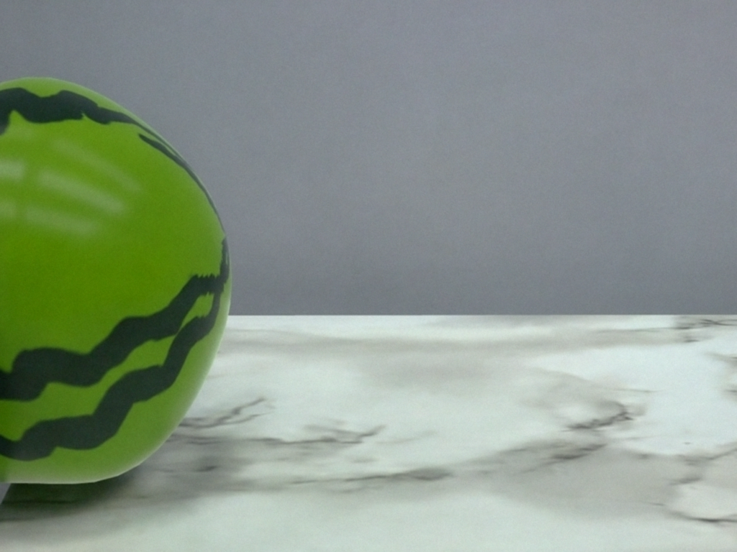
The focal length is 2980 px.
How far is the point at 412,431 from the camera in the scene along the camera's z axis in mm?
631

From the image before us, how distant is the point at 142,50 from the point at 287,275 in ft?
0.211

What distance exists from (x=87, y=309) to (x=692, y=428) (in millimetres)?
142

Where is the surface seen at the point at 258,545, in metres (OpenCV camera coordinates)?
(-0.021, 0.052, 0.572)

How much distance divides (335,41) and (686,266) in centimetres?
9.9

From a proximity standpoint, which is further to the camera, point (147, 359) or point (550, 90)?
point (550, 90)

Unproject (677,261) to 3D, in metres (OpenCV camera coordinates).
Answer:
(0.074, -0.004, 0.710)

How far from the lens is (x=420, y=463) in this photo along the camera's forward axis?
0.613m

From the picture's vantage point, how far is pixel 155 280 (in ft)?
1.868

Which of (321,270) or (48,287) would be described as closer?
(48,287)

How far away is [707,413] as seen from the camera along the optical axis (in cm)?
63.8

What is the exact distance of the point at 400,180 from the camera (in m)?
0.707

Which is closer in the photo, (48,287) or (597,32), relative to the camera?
(48,287)

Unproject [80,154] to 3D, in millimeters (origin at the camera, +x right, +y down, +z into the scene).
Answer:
(-55, -23, 571)

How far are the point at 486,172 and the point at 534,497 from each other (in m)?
0.132

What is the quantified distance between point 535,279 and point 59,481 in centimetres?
16.6

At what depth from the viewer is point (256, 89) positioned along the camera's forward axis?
0.703 meters

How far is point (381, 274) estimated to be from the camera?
28.14 inches

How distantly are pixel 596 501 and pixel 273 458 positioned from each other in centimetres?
7.0

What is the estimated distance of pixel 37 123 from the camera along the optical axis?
1.879 feet

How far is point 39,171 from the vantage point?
565 millimetres
